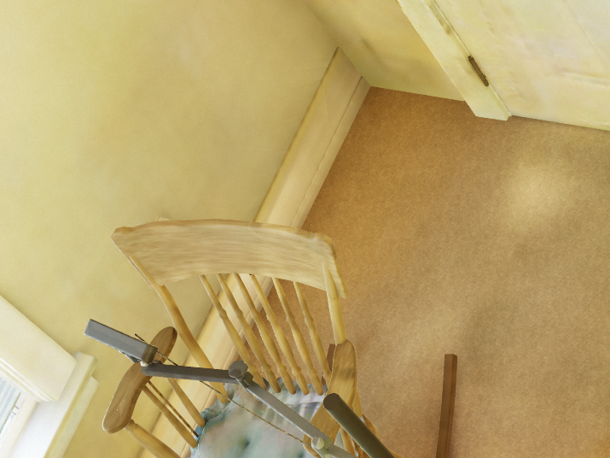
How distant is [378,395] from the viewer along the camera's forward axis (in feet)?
16.415

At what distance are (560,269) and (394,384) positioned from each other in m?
0.481

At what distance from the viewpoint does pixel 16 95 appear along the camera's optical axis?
14.625 ft

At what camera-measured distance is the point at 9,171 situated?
4.483 meters

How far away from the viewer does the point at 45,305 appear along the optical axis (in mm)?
4654

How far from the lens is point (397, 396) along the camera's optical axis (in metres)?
4.978

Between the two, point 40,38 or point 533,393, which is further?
point 533,393

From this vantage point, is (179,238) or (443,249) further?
(443,249)

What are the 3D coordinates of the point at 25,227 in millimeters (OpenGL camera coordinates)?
(-610, 3, -4554)

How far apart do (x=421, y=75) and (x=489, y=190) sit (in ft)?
1.217

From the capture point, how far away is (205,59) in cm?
495.9

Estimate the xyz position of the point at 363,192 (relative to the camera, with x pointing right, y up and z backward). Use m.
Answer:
(0.149, 0.093, -5.347)

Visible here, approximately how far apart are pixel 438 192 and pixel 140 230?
1.144m

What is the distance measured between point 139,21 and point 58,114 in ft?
1.050

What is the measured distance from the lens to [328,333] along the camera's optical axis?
16.947 feet

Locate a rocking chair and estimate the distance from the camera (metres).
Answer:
(288, 253), 4.217 metres

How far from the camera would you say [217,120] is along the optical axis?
5.042m

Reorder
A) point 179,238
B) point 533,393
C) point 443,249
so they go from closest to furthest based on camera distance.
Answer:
point 179,238, point 533,393, point 443,249
